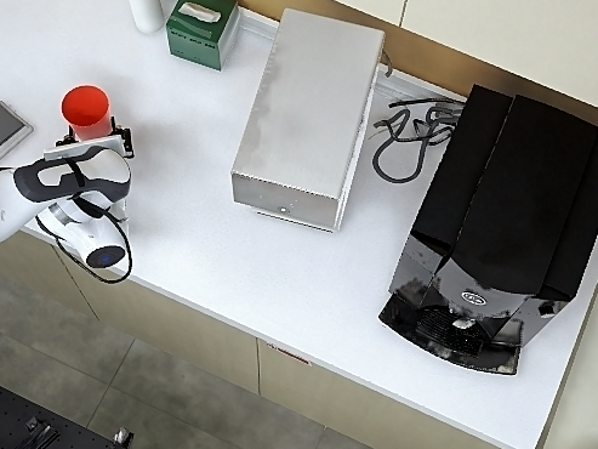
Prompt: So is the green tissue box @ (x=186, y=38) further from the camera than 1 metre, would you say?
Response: Yes

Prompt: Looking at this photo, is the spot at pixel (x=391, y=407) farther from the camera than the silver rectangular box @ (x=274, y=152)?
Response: Yes

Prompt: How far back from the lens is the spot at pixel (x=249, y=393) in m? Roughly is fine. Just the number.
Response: 2.6

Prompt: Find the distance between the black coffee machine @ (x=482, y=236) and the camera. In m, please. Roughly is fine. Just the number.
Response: 1.5

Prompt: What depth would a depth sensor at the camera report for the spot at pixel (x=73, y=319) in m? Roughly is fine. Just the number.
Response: 2.6

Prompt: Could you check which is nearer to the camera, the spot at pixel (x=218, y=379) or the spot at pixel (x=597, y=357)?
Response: spot at pixel (x=597, y=357)

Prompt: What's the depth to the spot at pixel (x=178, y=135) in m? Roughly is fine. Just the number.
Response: 1.9

